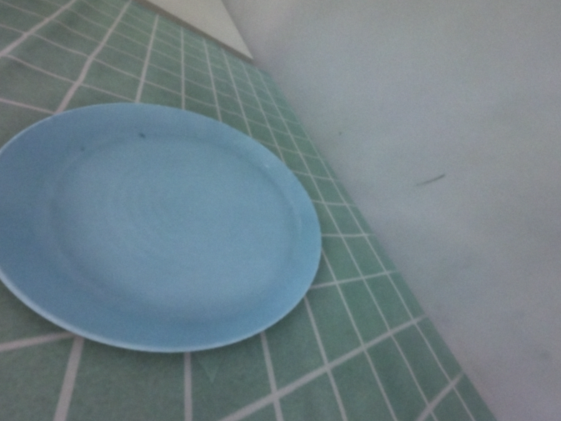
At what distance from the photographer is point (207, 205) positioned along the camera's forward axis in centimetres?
13.9

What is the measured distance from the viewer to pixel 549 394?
13.7cm

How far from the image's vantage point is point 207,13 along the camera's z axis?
0.54 metres

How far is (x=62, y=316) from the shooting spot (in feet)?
0.21

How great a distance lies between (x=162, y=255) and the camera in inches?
4.08

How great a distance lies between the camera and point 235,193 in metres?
0.16

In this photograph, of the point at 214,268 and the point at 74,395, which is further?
the point at 214,268

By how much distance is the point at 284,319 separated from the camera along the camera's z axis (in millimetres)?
119

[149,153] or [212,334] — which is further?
[149,153]

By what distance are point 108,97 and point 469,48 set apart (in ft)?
1.08

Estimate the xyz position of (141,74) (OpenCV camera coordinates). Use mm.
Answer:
(-150, -146, 206)

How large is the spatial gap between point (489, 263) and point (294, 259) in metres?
0.17

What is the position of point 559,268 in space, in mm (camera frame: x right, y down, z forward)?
(198, 42, 138)

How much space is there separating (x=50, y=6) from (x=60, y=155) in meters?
0.23

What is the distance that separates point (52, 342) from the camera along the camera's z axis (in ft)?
0.23

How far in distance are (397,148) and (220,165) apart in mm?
205
